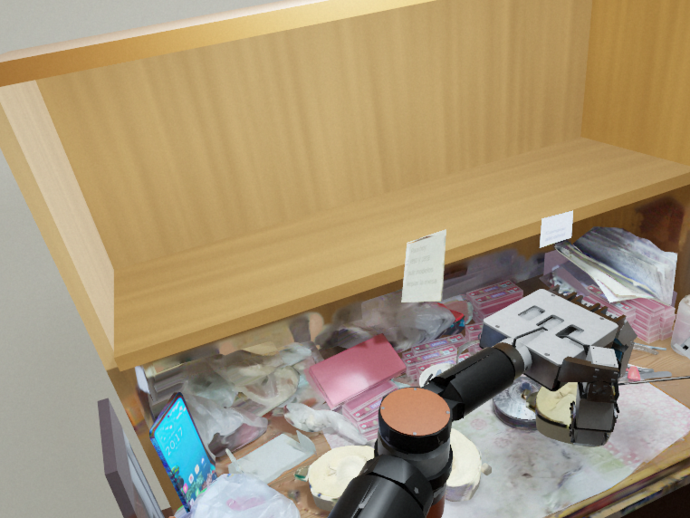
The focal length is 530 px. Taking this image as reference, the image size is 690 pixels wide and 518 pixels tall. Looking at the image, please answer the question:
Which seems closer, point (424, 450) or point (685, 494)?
point (424, 450)

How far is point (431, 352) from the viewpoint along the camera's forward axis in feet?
2.899

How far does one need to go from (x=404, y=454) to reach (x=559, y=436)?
0.907 ft

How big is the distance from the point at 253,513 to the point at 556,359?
1.373ft

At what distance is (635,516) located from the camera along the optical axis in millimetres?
1141

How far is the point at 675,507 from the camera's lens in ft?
3.345

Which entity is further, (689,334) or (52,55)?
(689,334)

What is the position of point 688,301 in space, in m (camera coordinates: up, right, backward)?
(-0.065, 0.521, -0.812)

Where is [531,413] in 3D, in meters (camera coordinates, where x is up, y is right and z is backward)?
(-0.220, 0.265, -0.745)

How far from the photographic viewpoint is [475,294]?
1.000 m

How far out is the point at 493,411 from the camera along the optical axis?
0.785 metres

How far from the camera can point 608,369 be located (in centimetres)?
51.3

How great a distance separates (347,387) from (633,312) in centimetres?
49.1

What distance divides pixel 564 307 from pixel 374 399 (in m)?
0.330

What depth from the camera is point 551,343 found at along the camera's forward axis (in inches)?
22.11

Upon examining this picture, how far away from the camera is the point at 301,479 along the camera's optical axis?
0.688 meters

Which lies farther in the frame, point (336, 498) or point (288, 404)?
point (288, 404)
